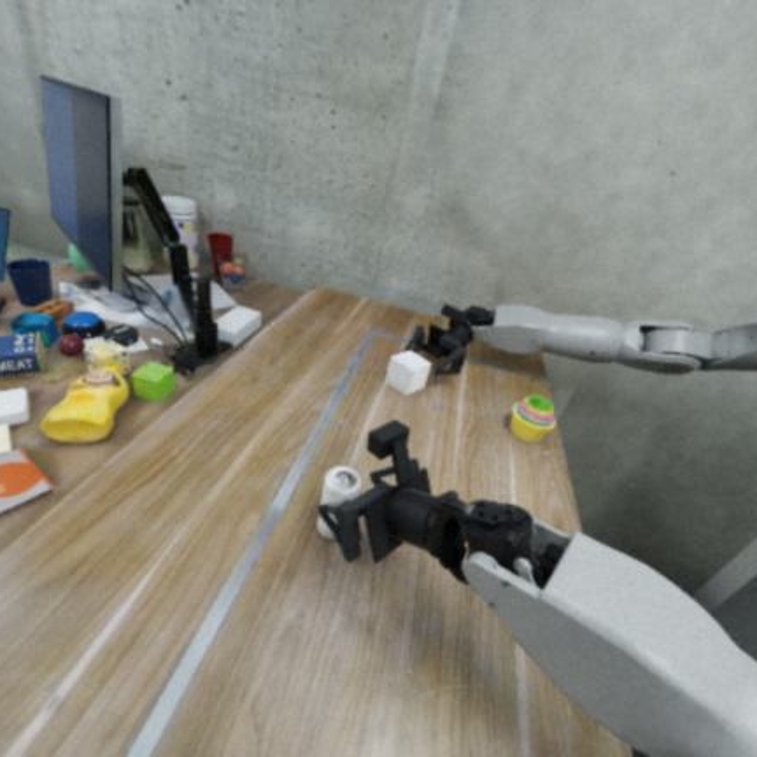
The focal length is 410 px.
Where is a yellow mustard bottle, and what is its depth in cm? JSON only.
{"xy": [83, 396], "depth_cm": 71.2}
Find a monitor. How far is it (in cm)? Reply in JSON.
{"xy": [79, 137], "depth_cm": 91.4}
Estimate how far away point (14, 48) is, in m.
1.27
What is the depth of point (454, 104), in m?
1.04
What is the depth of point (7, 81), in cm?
133.4
